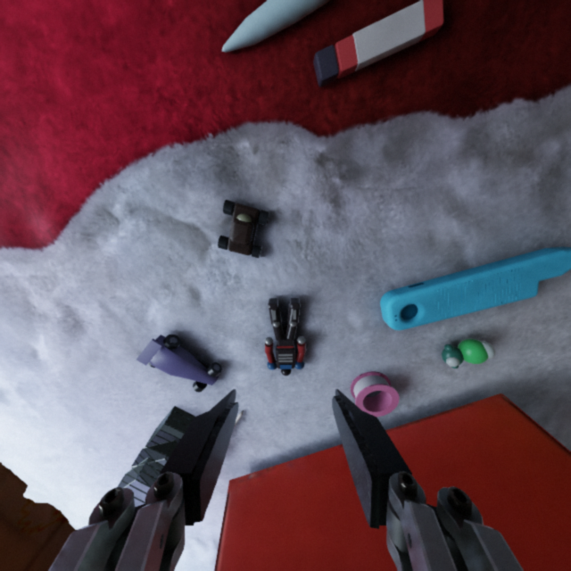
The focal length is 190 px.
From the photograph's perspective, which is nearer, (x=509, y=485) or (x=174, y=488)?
(x=174, y=488)

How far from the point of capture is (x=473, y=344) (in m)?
0.17

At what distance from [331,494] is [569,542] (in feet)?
0.49

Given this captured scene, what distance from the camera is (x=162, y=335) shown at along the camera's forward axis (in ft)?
0.58

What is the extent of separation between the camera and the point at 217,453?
0.275 feet

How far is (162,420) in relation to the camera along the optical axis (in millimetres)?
221

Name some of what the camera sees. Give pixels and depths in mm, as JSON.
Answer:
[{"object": "tiny dark toy buggy", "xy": [244, 241], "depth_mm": 141}, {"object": "small rectangular bar", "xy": [326, 70], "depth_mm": 114}, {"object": "purple toy car", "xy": [177, 364], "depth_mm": 175}, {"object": "pink spool", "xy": [373, 380], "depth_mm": 190}]

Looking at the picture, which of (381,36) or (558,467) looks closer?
(381,36)

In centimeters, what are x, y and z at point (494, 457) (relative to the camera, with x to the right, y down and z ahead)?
(17.0, 14.0, 15.7)

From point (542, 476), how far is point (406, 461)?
8.7 centimetres

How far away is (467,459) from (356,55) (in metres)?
0.30

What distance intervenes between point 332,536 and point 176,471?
0.19 m

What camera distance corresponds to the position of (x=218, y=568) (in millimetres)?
176

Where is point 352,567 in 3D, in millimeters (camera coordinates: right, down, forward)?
(50, 211, 145)

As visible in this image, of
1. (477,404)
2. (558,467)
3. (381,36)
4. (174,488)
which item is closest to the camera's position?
(174,488)

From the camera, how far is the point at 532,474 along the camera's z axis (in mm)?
143

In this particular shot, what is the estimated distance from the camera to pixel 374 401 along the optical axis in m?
0.20

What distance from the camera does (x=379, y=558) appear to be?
0.14 m
